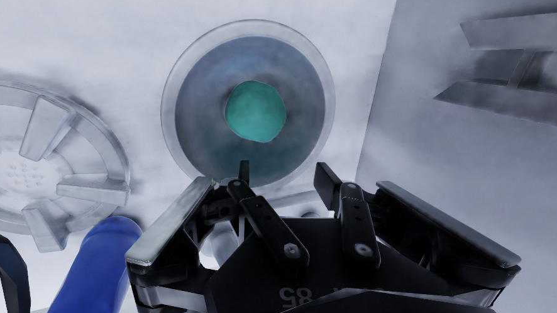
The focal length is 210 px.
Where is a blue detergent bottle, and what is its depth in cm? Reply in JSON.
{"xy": [96, 273], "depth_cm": 15.3}
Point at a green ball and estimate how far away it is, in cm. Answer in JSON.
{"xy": [265, 110], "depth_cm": 19.7}
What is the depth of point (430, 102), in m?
0.160
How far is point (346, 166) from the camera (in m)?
0.247
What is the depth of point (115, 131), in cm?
16.9
